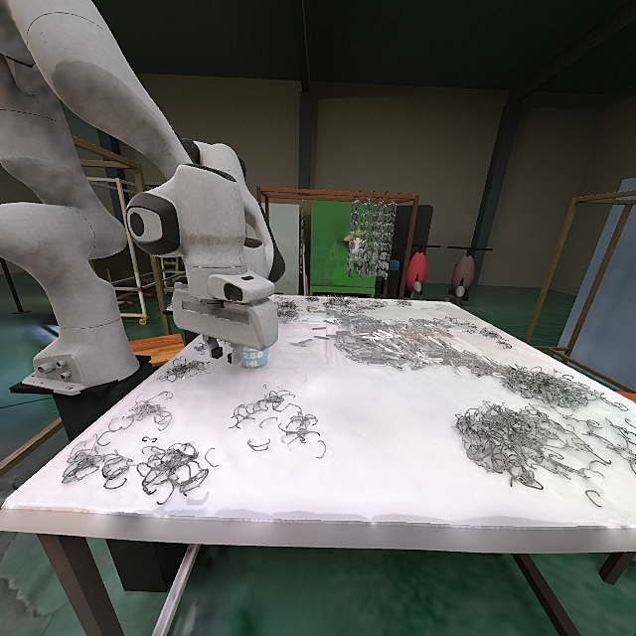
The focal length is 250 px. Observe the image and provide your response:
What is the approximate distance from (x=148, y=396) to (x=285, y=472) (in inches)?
14.77

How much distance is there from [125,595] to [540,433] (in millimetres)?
1314

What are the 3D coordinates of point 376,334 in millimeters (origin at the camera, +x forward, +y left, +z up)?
(920, -216, -61)

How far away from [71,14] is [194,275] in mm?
357

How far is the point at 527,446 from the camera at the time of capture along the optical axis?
1.513 ft

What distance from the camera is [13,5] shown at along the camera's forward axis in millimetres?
310

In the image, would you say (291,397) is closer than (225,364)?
Yes

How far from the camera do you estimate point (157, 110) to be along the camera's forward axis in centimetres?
40.1

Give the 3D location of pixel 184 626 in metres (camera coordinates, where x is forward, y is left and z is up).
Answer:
(0.755, 0.408, -0.943)

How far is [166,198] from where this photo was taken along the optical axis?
33.5cm

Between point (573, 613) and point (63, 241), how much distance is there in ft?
5.793

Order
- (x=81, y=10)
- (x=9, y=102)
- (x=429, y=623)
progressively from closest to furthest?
(x=81, y=10)
(x=9, y=102)
(x=429, y=623)

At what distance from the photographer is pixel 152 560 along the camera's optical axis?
2.518ft

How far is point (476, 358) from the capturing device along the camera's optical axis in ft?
2.503

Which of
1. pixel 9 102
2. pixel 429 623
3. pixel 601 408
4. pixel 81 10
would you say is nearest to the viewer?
pixel 81 10

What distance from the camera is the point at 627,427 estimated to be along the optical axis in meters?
0.524

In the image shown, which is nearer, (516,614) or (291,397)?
(291,397)

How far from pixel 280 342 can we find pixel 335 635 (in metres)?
0.905

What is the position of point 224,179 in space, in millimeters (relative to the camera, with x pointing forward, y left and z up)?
(324, 123, 182)

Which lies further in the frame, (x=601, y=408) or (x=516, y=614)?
(x=516, y=614)

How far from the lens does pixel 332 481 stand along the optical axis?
384 millimetres

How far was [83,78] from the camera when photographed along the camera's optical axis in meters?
0.328

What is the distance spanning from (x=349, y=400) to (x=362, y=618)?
0.798 metres
